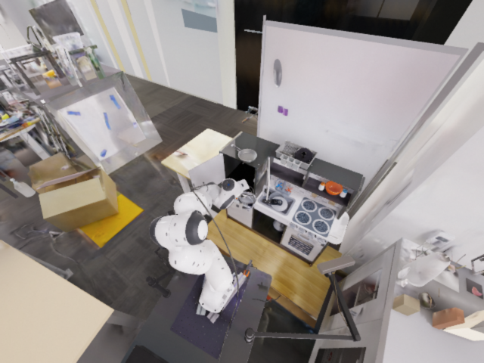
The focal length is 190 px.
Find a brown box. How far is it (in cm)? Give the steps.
Pixel: (439, 319)
Edge pixels: (432, 321), (463, 314)
Apparent size = √((463 − 432)² + (321 − 314)²) = 32 px
True size ≈ 12.6 cm
Depth = focal length × true size / apparent size = 190 × 12.6 / 32 = 74.8 cm
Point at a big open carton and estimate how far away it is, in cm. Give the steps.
Pixel: (78, 204)
Edge pixels: (72, 174), (85, 224)
Apparent size = √((85 − 72)² + (224 − 174)²) = 52 px
True size ≈ 63.6 cm
Depth = focal length × true size / apparent size = 190 × 63.6 / 52 = 232.4 cm
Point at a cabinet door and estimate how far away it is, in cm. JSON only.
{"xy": [365, 302], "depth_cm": 112.8}
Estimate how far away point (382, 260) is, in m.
1.194
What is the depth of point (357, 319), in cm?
112.3
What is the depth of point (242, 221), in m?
1.862
